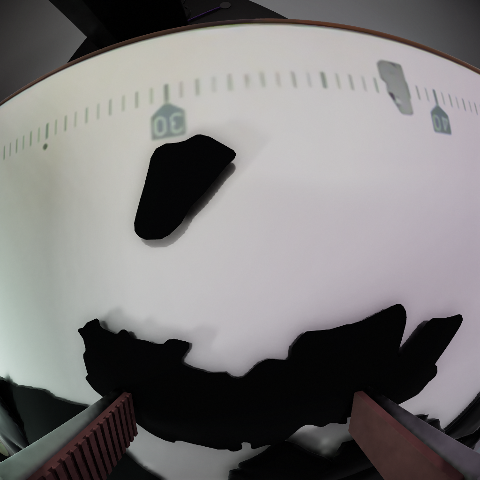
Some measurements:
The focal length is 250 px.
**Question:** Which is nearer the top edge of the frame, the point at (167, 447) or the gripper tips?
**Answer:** the gripper tips

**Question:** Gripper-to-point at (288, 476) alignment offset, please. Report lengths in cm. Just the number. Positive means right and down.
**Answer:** (+2.4, +5.5)

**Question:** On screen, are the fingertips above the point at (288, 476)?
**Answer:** yes

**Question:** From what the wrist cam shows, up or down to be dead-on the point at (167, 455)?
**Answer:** down

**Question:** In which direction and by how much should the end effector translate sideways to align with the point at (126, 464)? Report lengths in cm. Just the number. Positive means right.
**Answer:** -6.7

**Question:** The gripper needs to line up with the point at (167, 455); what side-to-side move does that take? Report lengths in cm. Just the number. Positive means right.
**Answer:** -3.9

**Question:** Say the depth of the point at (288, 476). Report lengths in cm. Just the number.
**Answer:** 8.3

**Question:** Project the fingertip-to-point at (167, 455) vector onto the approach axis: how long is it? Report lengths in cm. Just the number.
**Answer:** 1.1

